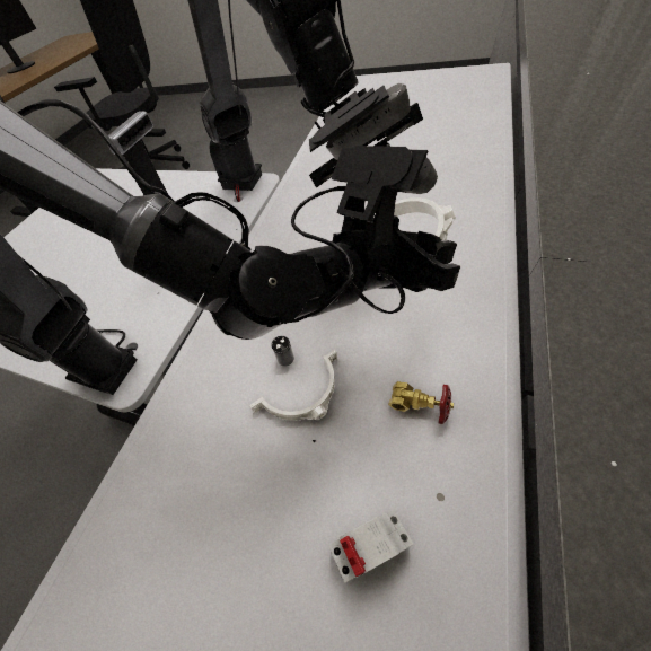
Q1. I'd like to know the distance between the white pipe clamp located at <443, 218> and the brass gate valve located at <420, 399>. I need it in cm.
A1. 21.6 centimeters

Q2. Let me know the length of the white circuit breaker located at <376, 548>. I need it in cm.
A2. 7.6 centimeters

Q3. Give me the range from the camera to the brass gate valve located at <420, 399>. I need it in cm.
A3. 39.6 centimeters

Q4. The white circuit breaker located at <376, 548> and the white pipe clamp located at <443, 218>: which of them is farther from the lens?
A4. the white pipe clamp

